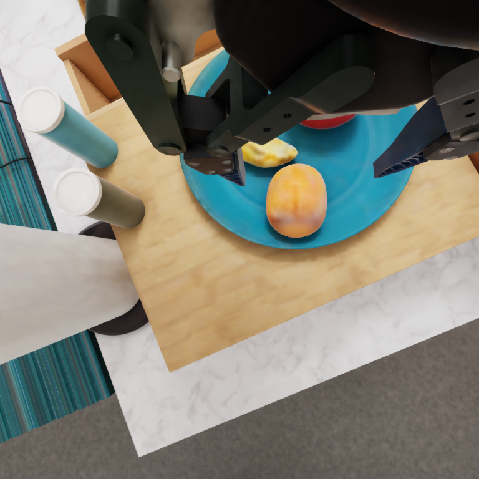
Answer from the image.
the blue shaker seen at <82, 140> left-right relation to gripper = left
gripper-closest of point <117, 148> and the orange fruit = orange fruit
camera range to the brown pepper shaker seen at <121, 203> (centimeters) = 23.9
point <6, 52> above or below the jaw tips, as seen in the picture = above
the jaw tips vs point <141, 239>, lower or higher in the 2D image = higher
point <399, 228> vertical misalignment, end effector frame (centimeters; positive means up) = -2.7
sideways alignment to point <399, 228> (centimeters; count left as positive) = -11.6
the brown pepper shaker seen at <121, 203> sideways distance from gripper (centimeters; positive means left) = 17.1
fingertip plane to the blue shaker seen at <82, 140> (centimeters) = 3.9
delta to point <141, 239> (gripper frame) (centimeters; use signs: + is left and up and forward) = [17.3, -3.8, 9.1]
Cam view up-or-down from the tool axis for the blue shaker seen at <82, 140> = up
